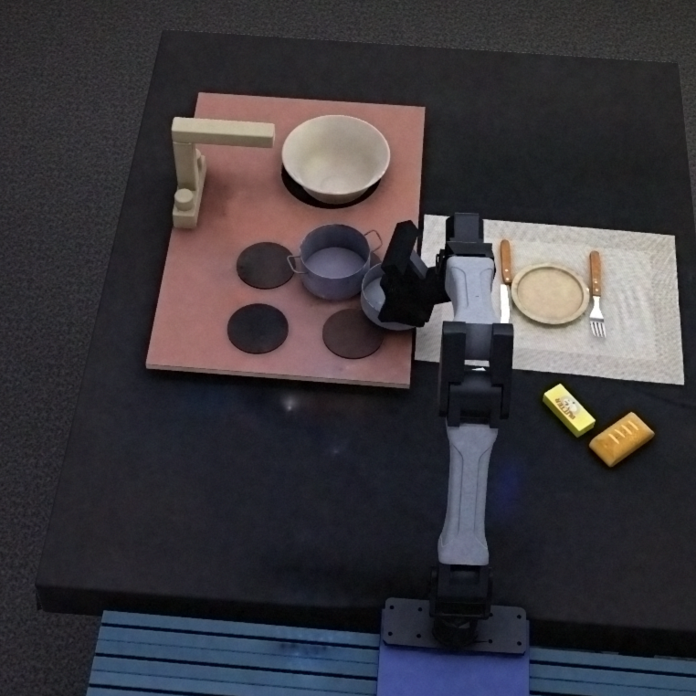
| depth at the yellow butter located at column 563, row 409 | 2.08 m |
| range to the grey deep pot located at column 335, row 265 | 2.20 m |
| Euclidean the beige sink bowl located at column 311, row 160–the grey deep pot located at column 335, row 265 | 0.26 m |
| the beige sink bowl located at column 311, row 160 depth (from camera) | 2.36 m |
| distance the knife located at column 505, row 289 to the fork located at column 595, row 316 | 0.15 m |
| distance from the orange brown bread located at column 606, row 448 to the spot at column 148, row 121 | 1.04 m |
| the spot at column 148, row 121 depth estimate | 2.46 m |
